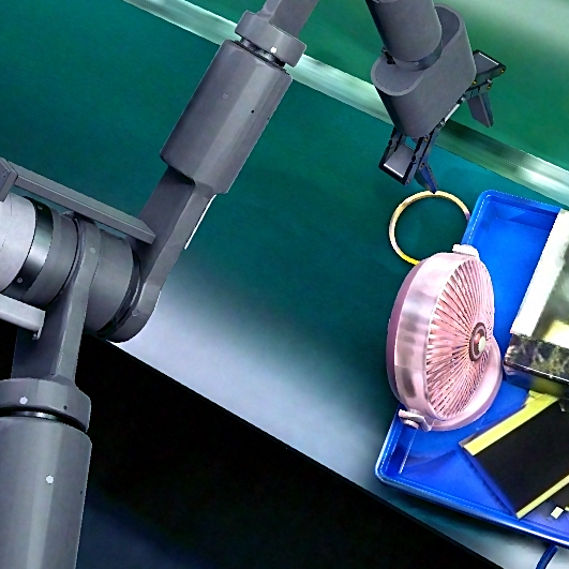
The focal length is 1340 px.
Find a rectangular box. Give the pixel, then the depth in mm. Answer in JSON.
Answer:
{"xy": [566, 286], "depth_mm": 1240}

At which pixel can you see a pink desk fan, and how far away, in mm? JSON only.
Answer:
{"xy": [451, 300], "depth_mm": 1175}

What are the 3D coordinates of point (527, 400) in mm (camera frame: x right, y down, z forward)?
(229, 109, 1263)

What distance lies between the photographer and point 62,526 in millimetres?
884

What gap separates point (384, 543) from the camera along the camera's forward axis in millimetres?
2020

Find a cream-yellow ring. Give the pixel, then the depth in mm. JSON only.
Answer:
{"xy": [460, 203], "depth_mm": 1370}

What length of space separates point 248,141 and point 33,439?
267 mm

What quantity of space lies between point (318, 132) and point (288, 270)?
164 millimetres

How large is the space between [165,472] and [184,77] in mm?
827

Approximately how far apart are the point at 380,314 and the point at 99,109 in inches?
16.63

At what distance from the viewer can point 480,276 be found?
3.940 ft

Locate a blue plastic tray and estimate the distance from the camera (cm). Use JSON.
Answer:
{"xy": [406, 465], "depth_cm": 126.5}

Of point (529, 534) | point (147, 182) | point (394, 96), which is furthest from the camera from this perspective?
point (147, 182)

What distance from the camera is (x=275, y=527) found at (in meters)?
2.068

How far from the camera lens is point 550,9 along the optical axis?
56.74 inches

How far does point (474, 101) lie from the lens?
1219 millimetres

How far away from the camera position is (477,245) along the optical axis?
1.324m

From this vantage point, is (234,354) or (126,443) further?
(126,443)

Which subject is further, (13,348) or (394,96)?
(13,348)

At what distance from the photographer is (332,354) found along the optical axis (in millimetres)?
1344

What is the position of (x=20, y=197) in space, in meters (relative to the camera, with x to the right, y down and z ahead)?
(-0.187, -0.062, 0.955)
